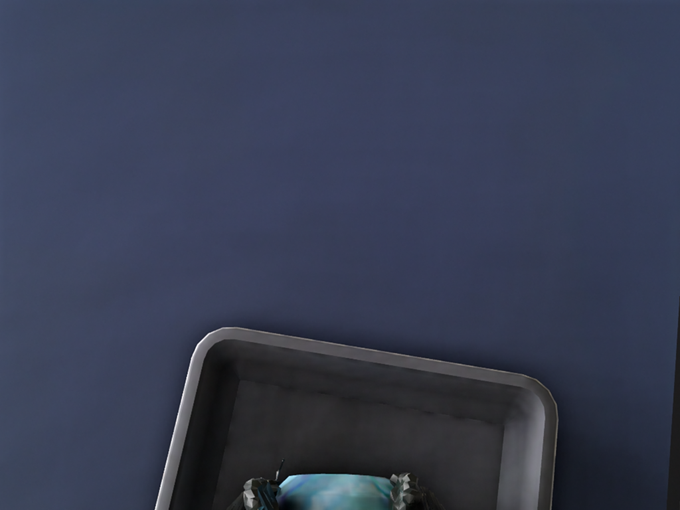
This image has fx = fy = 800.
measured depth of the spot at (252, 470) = 109 mm
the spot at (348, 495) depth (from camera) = 87 mm
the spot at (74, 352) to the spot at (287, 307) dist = 32 mm
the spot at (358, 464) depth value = 109 mm
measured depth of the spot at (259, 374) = 113 mm
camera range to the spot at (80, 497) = 111 mm
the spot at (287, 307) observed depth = 120 mm
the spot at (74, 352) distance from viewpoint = 118 mm
